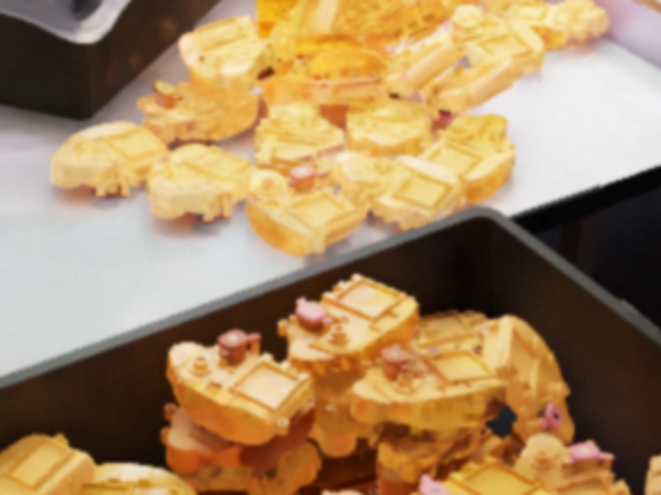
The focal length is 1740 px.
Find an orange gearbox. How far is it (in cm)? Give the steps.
Pixel: (470, 151)
Edge pixels: (447, 125), (508, 180)
Apparent size = sqrt((508 - 447)^2 + (180 - 125)^2) = 82 px
True size ≈ 7.5 cm
Depth = focal length * true size / apparent size = 1740 * 7.5 / 82 = 159.1 cm
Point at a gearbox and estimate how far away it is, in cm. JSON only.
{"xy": [5, 487], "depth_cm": 117.0}
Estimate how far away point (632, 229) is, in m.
2.889
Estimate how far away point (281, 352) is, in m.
1.333
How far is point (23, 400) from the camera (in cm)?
119.4
